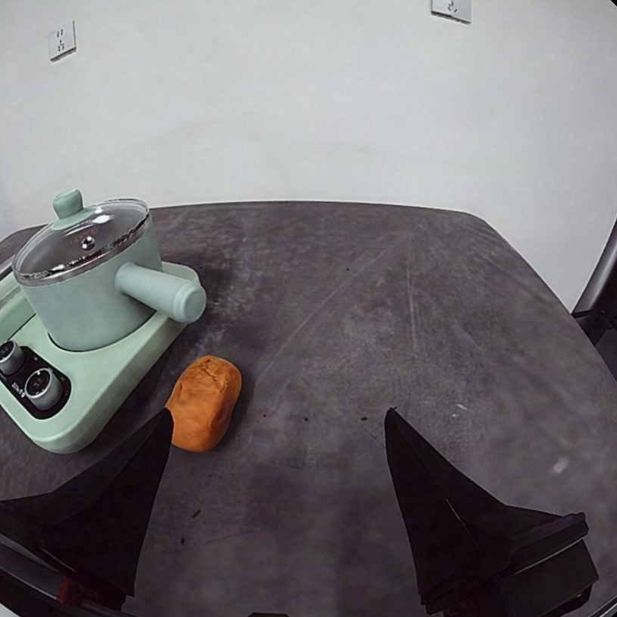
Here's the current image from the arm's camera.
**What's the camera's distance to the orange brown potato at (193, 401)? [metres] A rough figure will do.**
Roughly 0.21 metres from the viewpoint.

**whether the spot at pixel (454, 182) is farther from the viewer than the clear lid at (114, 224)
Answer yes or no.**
Yes

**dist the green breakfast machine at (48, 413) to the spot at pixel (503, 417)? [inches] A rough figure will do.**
That's roughly 17 inches.

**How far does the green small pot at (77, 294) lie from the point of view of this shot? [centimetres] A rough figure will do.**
The green small pot at (77, 294) sits about 20 centimetres away.

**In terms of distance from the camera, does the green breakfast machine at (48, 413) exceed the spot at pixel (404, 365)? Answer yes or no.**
No

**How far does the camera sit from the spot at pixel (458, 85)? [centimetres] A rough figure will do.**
It's roughly 48 centimetres from the lens.

